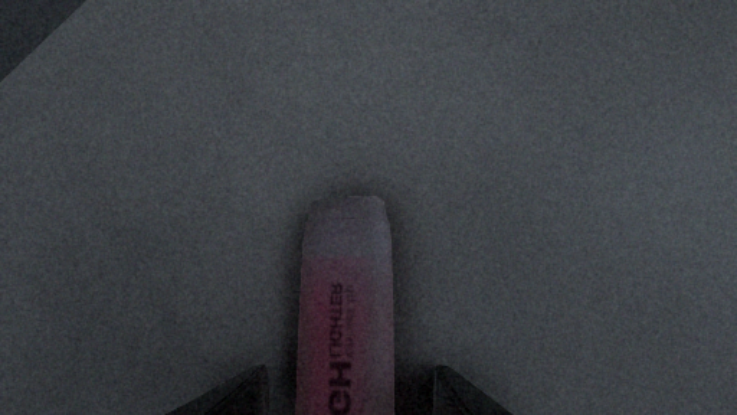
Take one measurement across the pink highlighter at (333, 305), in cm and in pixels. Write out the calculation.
True span ≈ 2.4 cm
Opposite edges: (299, 305), (392, 305)
Apparent span = 392 - 299 = 93 px
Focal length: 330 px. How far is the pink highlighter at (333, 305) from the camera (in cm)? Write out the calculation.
Depth = focal length × true span / apparent span = 330 × 2.4 / 93 = 8.5 cm
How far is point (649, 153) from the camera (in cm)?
8.8
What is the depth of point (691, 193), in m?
0.084
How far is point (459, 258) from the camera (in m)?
0.091
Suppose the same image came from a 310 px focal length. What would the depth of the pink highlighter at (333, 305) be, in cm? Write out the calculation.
Depth = focal length × true span / apparent span = 310 × 2.4 / 93 = 8.0 cm
